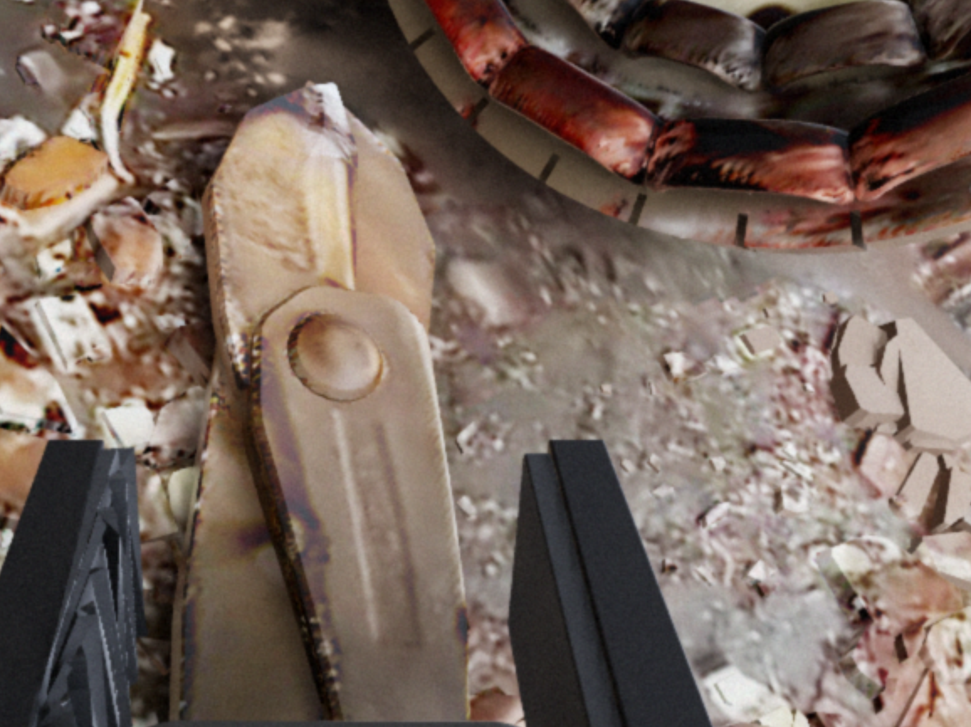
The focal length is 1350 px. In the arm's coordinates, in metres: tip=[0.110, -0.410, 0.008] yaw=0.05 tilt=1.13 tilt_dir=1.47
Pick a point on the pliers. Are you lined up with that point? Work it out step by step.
Pliers: pixel (321, 323)
Where the gripper would land if lowered vertically: (283, 596)
Offset right in the image ≈ 0.002 m
Offset up in the image ≈ 0.040 m
Image right, in the arm's axes = (cos(yaw), sin(yaw)) = (cos(0.05), sin(0.05)) = (0.999, 0.050)
Image up, in the arm's axes = (-sin(yaw), cos(yaw)) = (-0.050, 0.999)
Move = offset right × image right + offset up × image up = 0.002 × (0.999, 0.050) + 0.040 × (-0.050, 0.999) = (0.000, 0.040) m
Goal = tip + move = (0.110, -0.410) + (0.000, 0.040) = (0.110, -0.370) m
Length of the move = √(0.000² + 0.040²) = 0.040 m
Lined up (within 0.02 m)? 0.040 ≥ 0.02, so no
